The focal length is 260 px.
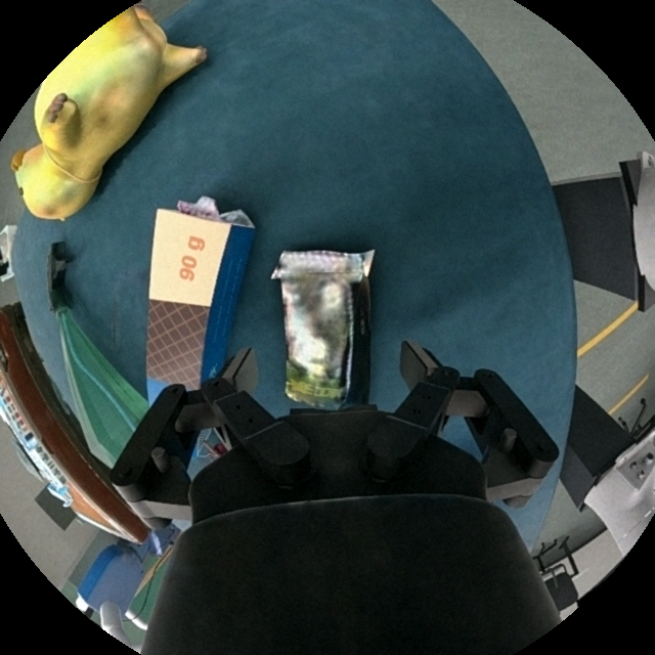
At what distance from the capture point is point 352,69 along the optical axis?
0.119 metres

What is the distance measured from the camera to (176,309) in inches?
5.78

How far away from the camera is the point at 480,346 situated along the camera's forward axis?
17.9cm

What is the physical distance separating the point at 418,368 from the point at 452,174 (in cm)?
13.2

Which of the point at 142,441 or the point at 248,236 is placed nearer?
the point at 142,441

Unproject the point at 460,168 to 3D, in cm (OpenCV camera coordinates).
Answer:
(9.1, -10.9, 13.8)

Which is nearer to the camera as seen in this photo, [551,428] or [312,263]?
[312,263]

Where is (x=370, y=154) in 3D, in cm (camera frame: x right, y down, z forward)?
(2.9, -11.4, 14.3)

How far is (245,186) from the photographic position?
0.157m

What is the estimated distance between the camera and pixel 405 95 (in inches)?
4.86

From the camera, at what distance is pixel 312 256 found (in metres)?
0.158

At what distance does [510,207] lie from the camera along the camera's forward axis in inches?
5.58

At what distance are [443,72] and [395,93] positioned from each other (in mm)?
49

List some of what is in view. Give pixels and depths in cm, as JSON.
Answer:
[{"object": "green spray bottle", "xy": [101, 395], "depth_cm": 18.0}, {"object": "yellow toy", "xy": [120, 125], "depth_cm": 10.1}, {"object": "wafer box", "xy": [199, 314], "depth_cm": 14.6}]

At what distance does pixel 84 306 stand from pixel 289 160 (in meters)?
0.276

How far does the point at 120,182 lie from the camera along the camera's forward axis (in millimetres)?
158

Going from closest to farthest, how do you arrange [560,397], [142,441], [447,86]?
[142,441] < [447,86] < [560,397]

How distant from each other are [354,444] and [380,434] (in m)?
0.012
